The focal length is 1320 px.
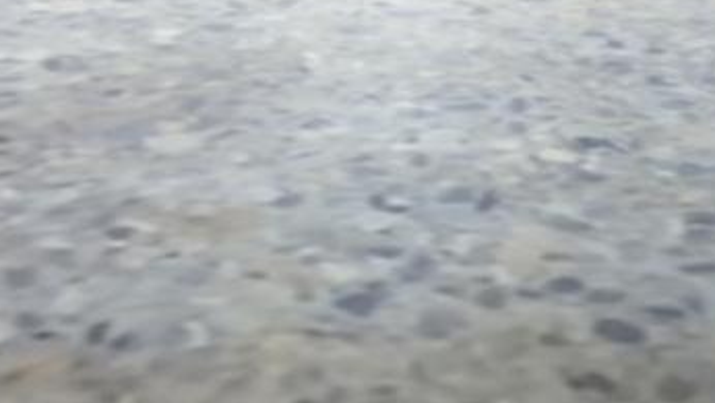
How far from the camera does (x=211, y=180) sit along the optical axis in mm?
359

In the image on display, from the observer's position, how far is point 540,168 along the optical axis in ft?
1.196

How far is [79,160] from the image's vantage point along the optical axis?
373 millimetres

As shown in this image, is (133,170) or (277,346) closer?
(277,346)

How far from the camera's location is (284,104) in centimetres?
41.1

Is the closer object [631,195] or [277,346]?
[277,346]

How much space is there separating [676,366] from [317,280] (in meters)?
0.086

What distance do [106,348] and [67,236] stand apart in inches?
2.21

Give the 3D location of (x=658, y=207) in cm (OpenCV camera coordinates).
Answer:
(7.9, 0.1, 34.0)

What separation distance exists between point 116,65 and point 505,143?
139mm

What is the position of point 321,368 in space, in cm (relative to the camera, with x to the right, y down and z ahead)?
(-0.7, 3.4, 27.2)

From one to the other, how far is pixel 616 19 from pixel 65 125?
0.209 meters

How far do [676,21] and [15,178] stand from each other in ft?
0.825

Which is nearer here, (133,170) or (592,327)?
(592,327)

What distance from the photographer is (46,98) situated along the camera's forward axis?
41.7 centimetres

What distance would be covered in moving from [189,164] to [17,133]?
56 mm

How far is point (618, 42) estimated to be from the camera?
466 millimetres

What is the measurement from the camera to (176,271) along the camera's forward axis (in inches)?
12.29

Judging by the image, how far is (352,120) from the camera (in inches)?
15.68

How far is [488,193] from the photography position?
1.148ft

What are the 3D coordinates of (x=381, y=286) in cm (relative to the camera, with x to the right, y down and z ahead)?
(0.5, 2.0, 30.4)
